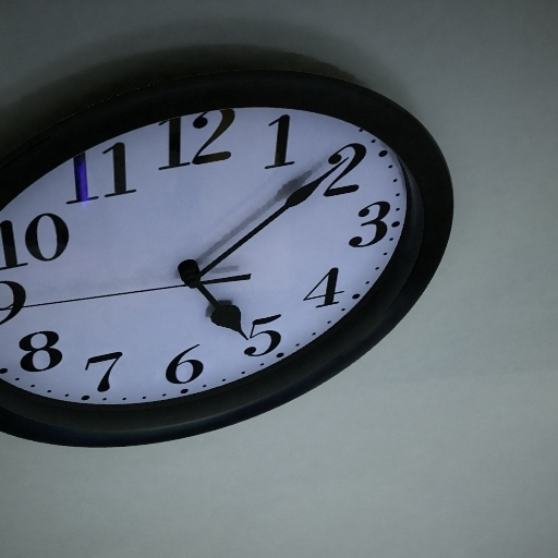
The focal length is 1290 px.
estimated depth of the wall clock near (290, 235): 591 millimeters
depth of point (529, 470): 913 millimeters
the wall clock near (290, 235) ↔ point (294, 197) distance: 38 millimeters
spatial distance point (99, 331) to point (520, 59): 230 millimeters
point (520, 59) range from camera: 579 millimeters
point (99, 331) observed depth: 602 millimeters
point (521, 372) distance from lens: 800 millimeters
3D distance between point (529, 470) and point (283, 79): 504 millimeters
